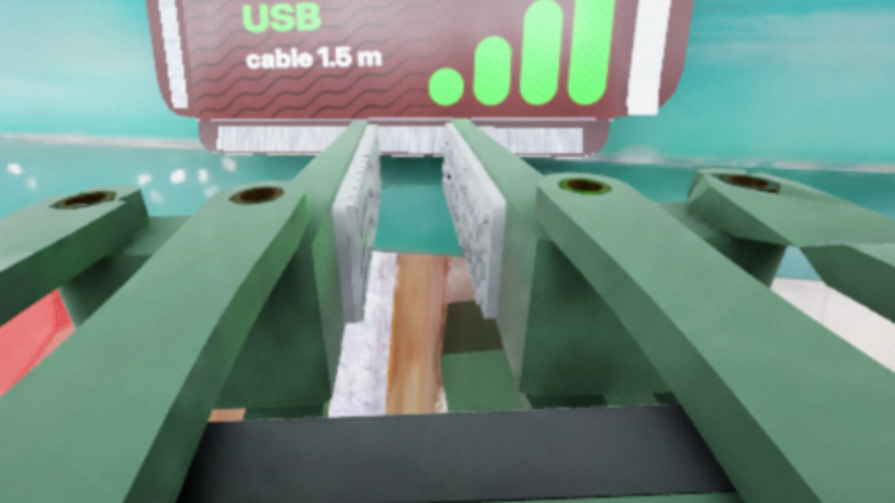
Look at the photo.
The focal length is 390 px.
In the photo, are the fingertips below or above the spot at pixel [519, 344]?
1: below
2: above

2

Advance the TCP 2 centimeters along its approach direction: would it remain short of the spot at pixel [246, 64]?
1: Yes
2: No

1

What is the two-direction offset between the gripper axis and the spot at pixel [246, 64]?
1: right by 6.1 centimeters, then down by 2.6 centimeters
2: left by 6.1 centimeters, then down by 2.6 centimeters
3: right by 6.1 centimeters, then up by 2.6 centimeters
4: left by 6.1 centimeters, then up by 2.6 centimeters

4

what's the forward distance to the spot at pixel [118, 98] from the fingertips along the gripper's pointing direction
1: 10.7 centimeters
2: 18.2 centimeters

1

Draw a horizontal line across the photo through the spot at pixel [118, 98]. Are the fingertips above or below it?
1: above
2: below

2

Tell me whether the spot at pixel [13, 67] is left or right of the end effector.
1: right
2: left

2

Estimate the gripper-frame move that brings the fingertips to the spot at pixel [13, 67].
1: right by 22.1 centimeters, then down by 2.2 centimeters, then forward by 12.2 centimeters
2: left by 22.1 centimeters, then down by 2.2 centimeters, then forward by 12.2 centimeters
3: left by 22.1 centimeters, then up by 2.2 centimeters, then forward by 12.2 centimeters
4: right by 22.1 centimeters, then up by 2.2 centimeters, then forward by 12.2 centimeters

3

